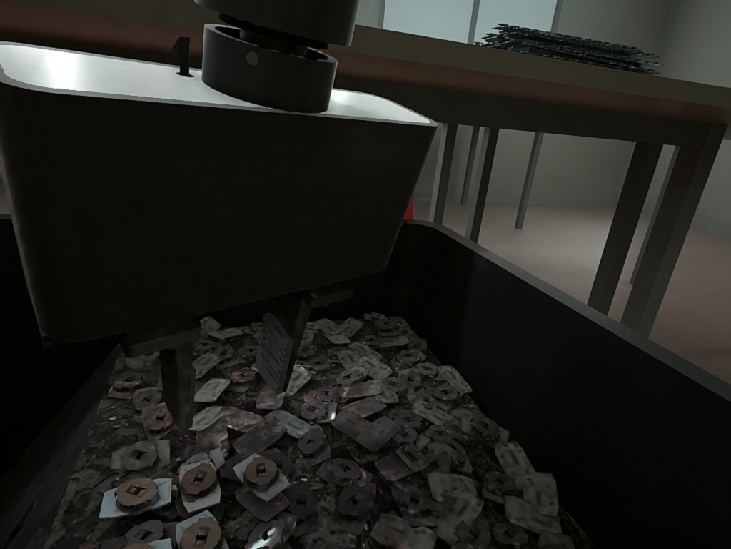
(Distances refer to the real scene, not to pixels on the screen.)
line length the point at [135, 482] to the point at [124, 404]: 86 mm
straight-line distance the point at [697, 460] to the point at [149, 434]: 294 mm
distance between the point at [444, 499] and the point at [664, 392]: 125 mm
